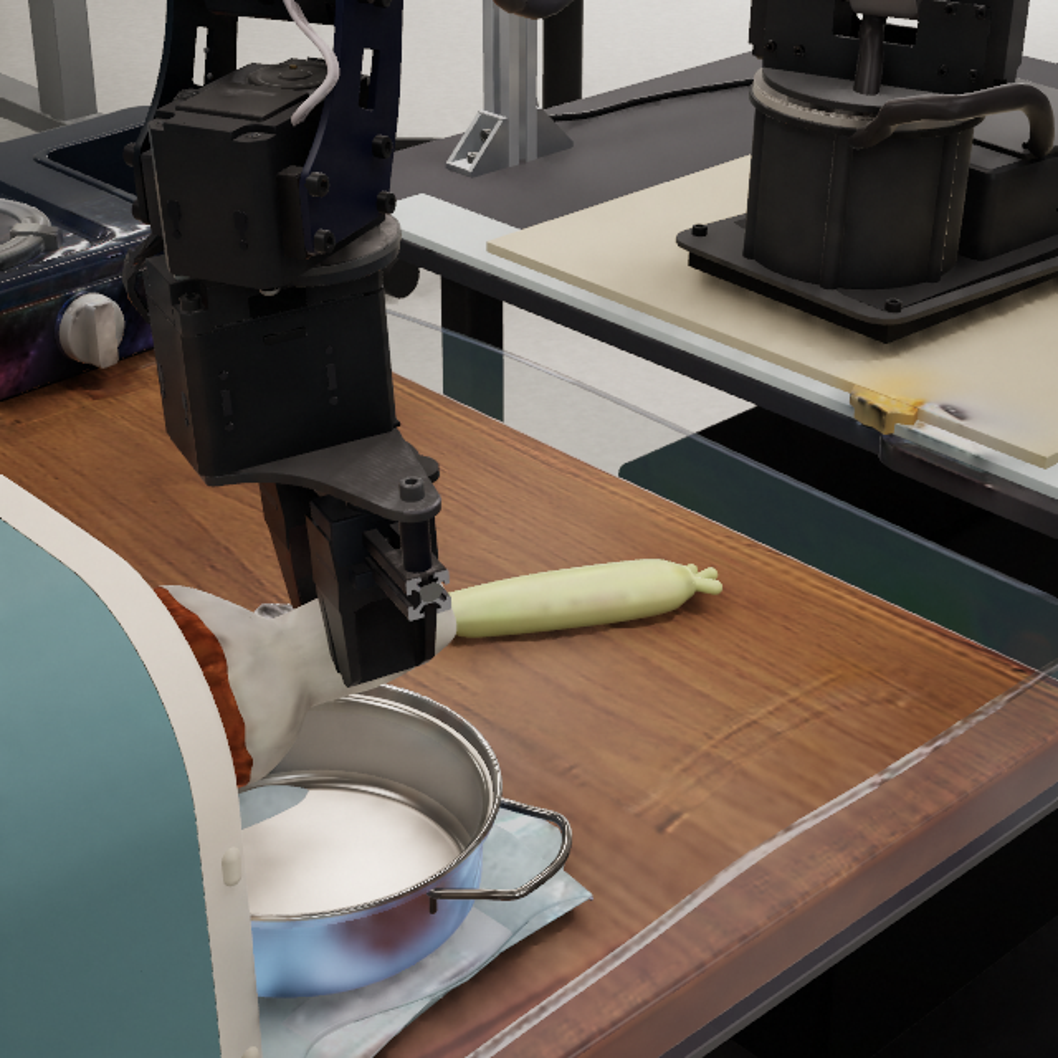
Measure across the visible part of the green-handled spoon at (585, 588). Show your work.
True size ~ 2.0 cm
Edges: (583, 567), (590, 626)
Size in pixels = sqrt((590 - 583)**2 + (626 - 567)**2) = 59 px
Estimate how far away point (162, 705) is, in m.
0.365
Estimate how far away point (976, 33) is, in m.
0.802
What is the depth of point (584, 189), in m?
1.033
